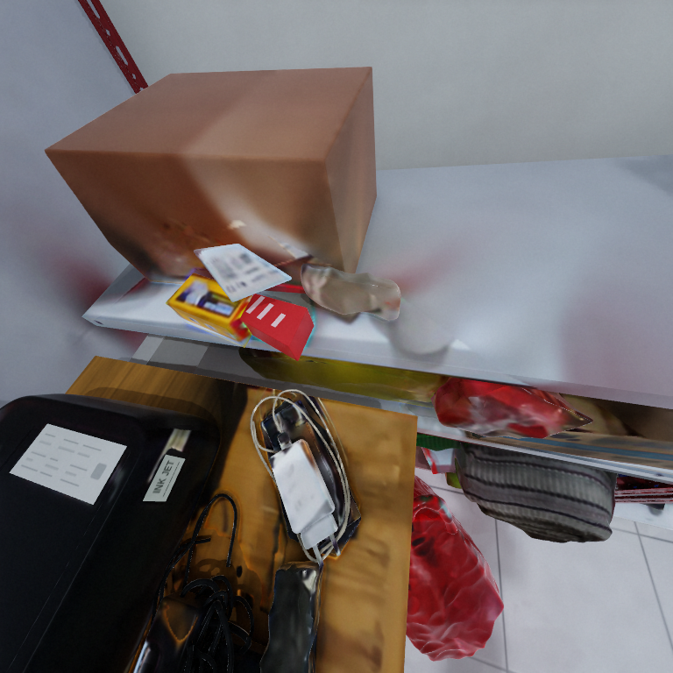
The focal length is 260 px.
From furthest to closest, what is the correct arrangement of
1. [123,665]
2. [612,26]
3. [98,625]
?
1. [612,26]
2. [123,665]
3. [98,625]

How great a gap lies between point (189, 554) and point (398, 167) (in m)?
0.73

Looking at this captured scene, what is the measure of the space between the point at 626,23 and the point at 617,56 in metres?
0.03

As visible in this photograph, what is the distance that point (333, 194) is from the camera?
0.23m

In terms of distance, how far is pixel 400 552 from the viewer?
0.26m

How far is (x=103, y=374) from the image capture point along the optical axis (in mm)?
454

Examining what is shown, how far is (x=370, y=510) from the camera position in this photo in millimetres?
285

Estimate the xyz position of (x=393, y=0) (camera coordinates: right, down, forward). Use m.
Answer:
(0.084, -0.498, 0.384)

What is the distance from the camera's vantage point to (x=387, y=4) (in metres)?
0.39

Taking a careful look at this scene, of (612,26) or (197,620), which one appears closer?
(197,620)

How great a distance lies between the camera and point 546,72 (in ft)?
1.33

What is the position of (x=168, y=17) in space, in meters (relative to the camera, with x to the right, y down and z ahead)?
(-0.296, -0.563, 0.456)

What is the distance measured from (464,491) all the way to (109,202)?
31.66 inches

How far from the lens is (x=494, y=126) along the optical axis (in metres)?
0.48

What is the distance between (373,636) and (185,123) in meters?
0.53

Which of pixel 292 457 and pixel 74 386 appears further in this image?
pixel 74 386

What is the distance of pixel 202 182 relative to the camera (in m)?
0.24
